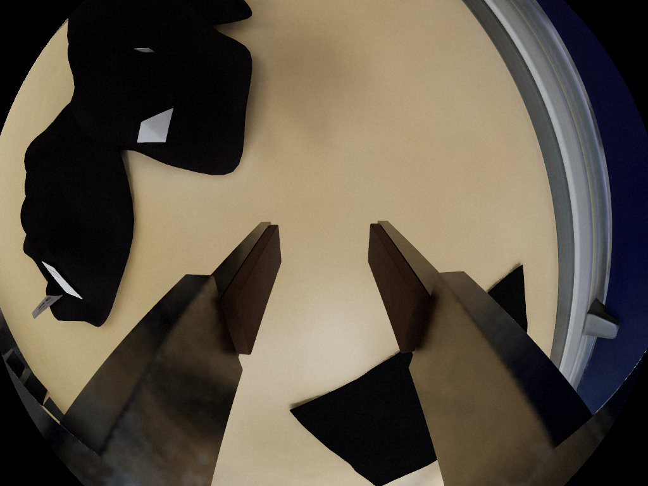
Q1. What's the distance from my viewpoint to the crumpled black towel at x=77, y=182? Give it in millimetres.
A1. Looks like 109 millimetres.

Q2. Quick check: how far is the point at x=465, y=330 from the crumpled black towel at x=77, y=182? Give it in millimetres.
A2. Around 240 millimetres, point to point.

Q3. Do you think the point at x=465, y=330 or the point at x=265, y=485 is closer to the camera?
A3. The point at x=465, y=330 is nearer the lens.

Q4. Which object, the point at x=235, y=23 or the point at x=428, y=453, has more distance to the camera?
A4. My answer is the point at x=428, y=453.

